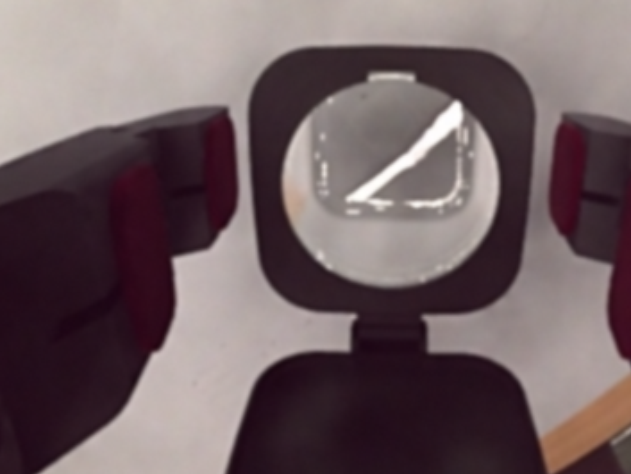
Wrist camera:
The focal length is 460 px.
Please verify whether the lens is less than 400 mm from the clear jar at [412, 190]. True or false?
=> True.
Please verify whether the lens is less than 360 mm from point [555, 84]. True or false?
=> True.
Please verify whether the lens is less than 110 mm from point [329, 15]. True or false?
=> False.
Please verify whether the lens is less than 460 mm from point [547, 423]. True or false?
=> True.
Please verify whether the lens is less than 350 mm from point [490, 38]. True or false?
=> True.
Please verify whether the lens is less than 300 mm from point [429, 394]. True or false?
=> True.
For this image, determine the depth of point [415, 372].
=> About 125 mm.
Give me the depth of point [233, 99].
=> About 194 mm.
